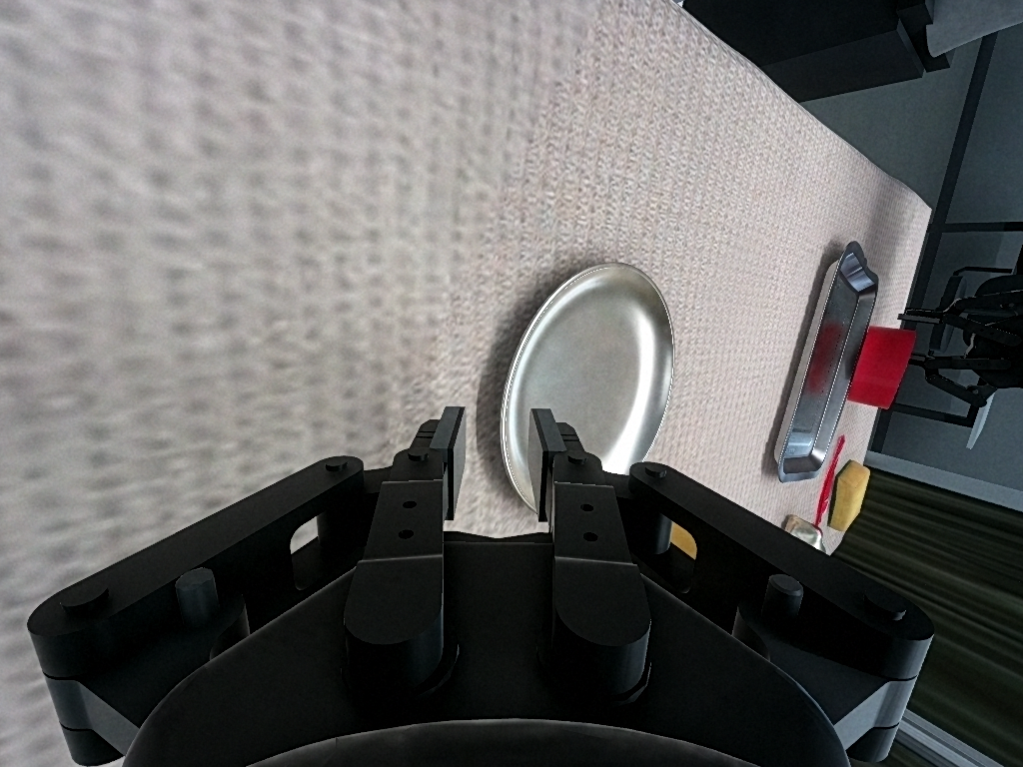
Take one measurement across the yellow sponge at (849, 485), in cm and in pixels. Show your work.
Physical span: about 11.4 cm
Edge pixels: (837, 530), (856, 461)
Span in pixels = sqrt((856 - 837)^2 + (530 - 461)^2) = 72 px
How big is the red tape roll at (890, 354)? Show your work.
Physical span: about 9.8 cm
Edge pixels: (870, 405), (893, 328)
Span in pixels = sqrt((893 - 870)^2 + (405 - 328)^2) = 80 px
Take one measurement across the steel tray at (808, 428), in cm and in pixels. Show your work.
Physical span: about 25.7 cm
Edge pixels: (793, 482), (862, 250)
Span in pixels = sqrt((862 - 793)^2 + (482 - 250)^2) = 242 px
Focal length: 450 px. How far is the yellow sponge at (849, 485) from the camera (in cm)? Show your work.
Distance = focal length * physical span / span in pixels = 450 * 11.4 / 72 = 71.2 cm
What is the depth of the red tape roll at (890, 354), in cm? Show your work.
Distance = focal length * physical span / span in pixels = 450 * 9.8 / 80 = 55.1 cm
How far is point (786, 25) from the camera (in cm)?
51.1
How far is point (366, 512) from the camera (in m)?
0.106
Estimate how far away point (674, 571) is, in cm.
10.5
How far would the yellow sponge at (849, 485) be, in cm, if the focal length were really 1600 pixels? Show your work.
Distance = focal length * physical span / span in pixels = 1600 * 11.4 / 72 = 253.3 cm
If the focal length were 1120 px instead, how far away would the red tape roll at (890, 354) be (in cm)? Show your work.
Distance = focal length * physical span / span in pixels = 1120 * 9.8 / 80 = 137.2 cm
